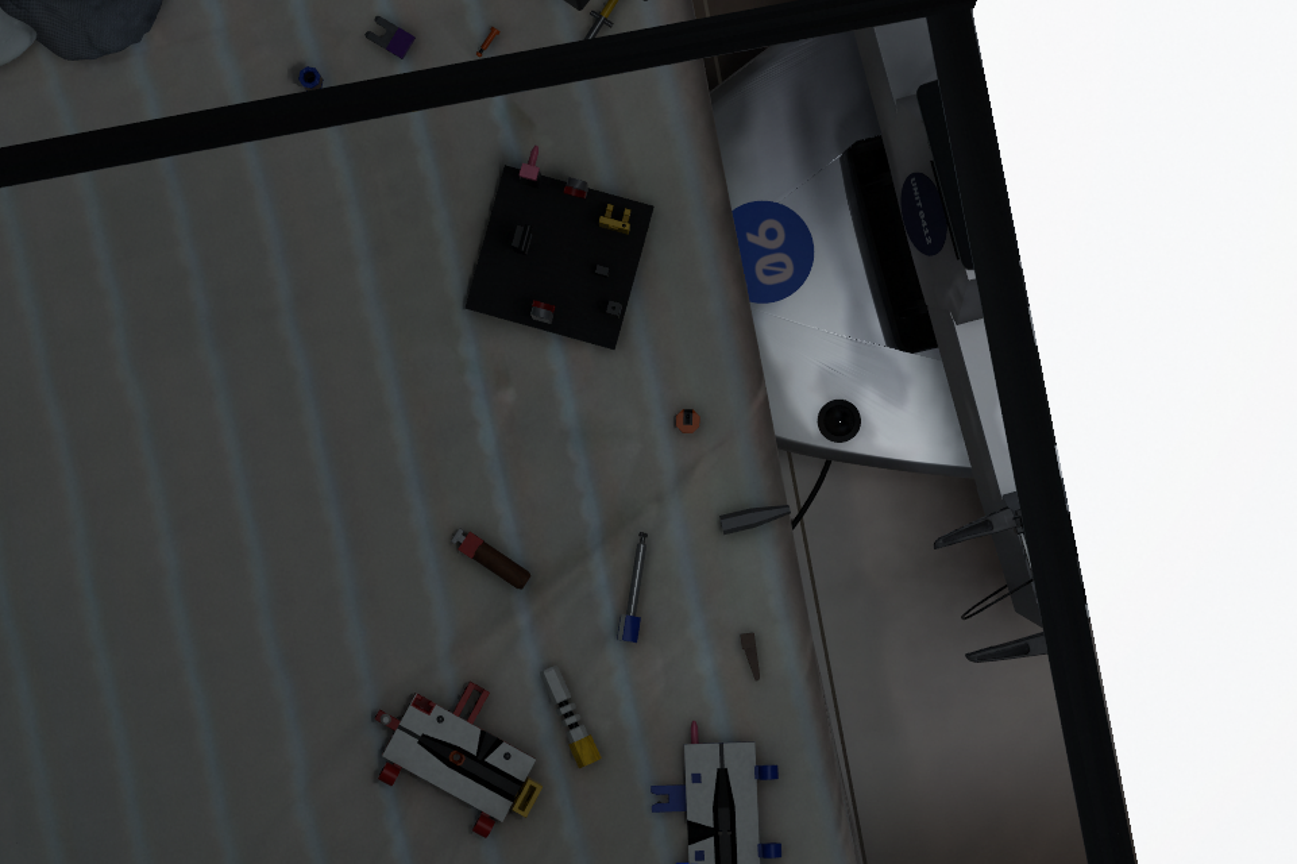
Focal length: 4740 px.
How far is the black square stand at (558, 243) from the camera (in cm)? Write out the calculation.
True span ≈ 14.4 cm
Edges: (488, 224), (638, 265)
Span in the image = sqrt((638 - 488)^2 + (265 - 224)^2) = 156 px
Depth = focal length * true span / span in the image = 4740 * 14.4 / 156 = 437.5 cm
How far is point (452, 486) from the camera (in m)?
4.393
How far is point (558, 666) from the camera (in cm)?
436.7
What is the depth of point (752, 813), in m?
4.333
